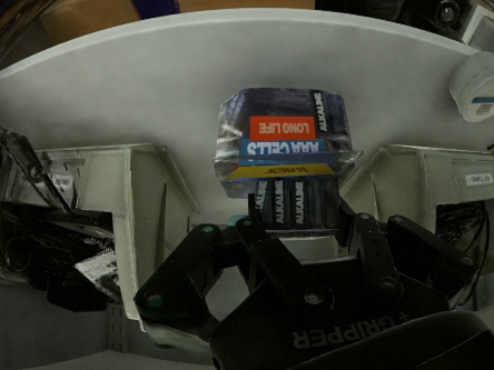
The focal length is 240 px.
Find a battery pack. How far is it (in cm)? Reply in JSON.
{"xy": [295, 170], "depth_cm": 12.2}
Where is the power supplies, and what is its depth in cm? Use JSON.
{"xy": [101, 271], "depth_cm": 17.6}
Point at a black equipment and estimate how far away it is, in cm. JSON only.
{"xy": [443, 16], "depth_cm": 27.0}
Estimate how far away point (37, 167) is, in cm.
12.8
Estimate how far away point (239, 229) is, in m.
0.109
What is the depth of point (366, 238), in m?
0.089
